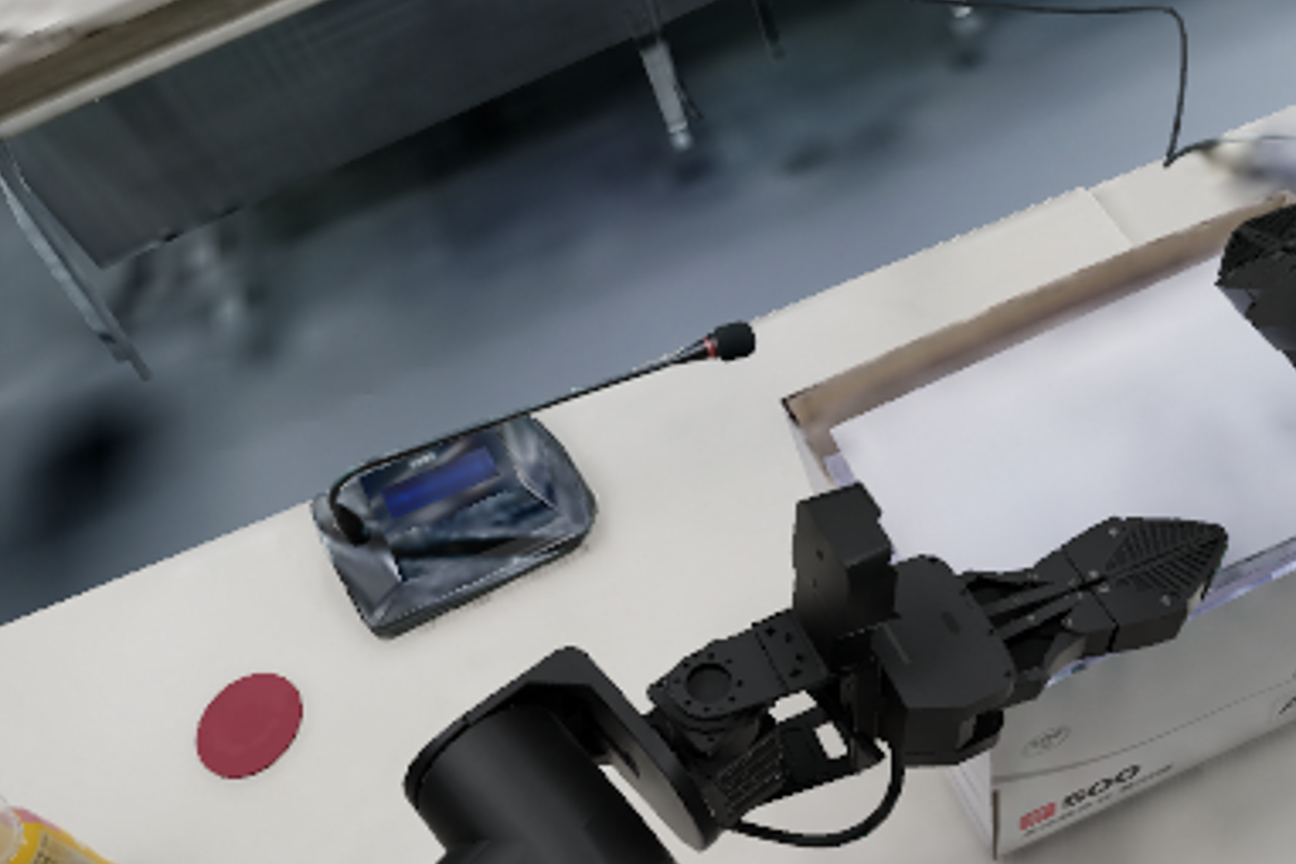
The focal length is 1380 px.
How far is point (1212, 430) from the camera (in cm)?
75.7
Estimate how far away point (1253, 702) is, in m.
0.82
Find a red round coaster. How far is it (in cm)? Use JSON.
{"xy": [270, 716], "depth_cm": 108.0}
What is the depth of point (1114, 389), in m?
0.80
